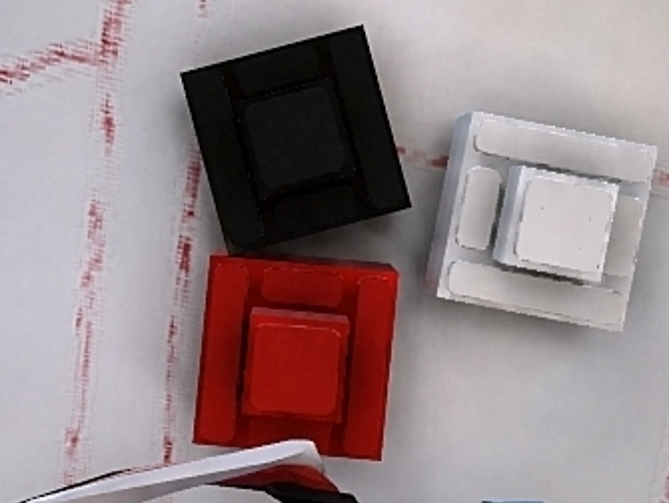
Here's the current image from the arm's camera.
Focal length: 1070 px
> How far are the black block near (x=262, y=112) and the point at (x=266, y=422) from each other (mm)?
Roughly 52 mm.
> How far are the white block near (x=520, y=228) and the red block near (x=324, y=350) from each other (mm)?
Roughly 36 mm.
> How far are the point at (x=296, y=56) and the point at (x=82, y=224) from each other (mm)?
Roughly 53 mm.
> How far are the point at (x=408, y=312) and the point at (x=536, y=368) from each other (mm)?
Roughly 26 mm.
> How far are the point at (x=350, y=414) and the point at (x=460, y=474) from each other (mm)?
Roughly 34 mm.
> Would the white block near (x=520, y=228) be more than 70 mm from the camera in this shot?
yes
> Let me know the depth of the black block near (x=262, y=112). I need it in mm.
I'd say 167 mm.
